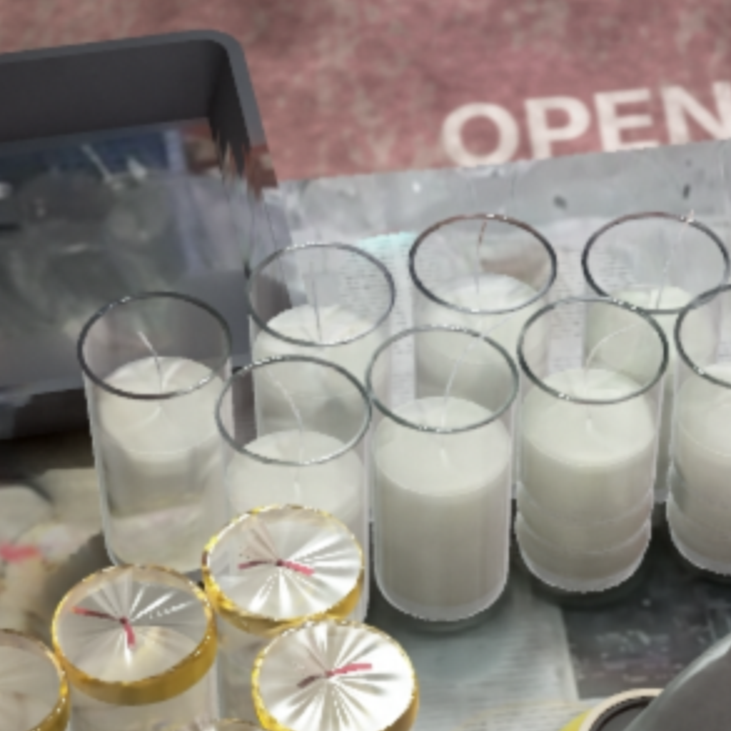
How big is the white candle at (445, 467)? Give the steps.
Physical span: about 16.7 cm
Edge pixels: (439, 324), (452, 621)
Span in the image = sqrt((452 - 439)^2 + (621 - 324)^2) = 297 px
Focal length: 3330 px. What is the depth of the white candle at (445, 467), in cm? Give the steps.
Depth = focal length * physical span / span in the image = 3330 * 16.7 / 297 = 187.2 cm
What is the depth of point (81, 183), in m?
2.085
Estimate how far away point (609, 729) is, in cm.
174.3
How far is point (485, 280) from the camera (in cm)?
185.4
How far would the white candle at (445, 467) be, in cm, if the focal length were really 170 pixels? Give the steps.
Depth = focal length * physical span / span in the image = 170 * 16.7 / 297 = 9.6 cm
